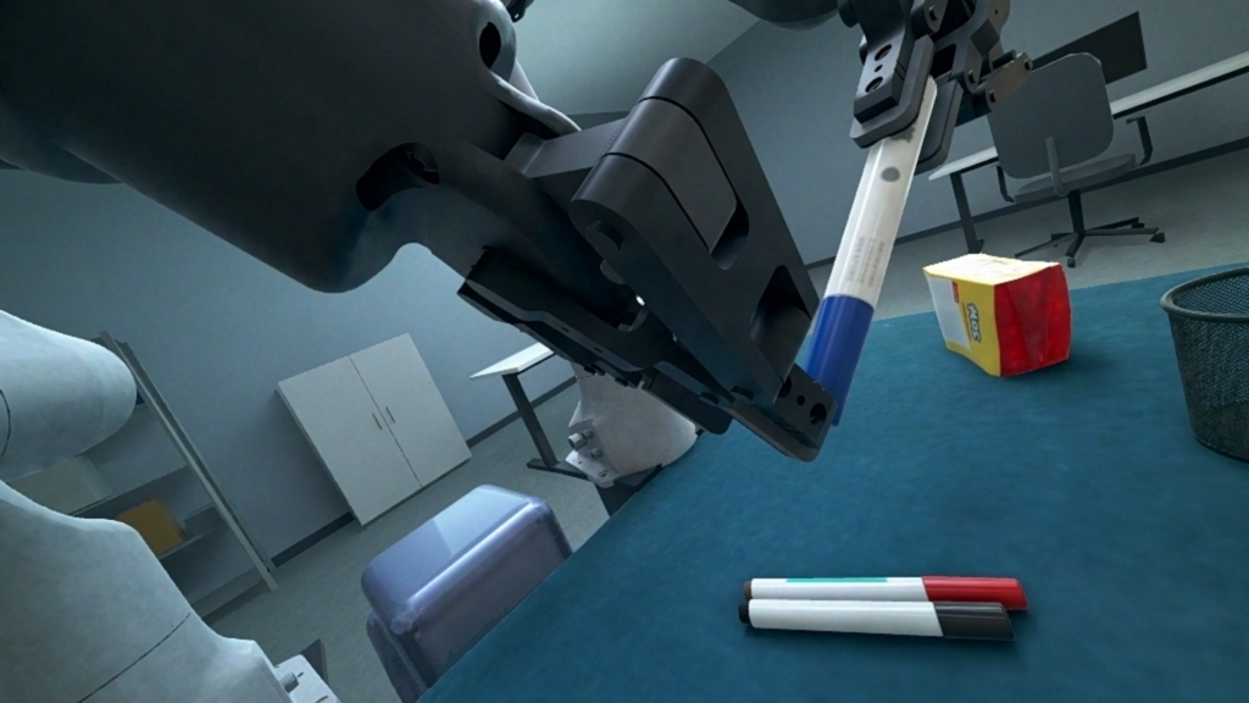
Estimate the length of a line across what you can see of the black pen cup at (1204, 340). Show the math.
True size ≈ 11.0 cm
Opposite edges: (1204, 277), (1204, 446)
Size in pixels = 446 − 277 = 169 px
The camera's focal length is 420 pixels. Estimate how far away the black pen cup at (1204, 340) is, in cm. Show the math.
Depth = focal length × true size ÷ size in pixels = 420 × 11.0 ÷ 169 = 27.3 cm
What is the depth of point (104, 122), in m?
0.062
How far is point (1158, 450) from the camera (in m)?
0.284
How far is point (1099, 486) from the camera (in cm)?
27.7
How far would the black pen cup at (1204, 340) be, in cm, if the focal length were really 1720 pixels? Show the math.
Depth = focal length × true size ÷ size in pixels = 1720 × 11.0 ÷ 169 = 112.0 cm
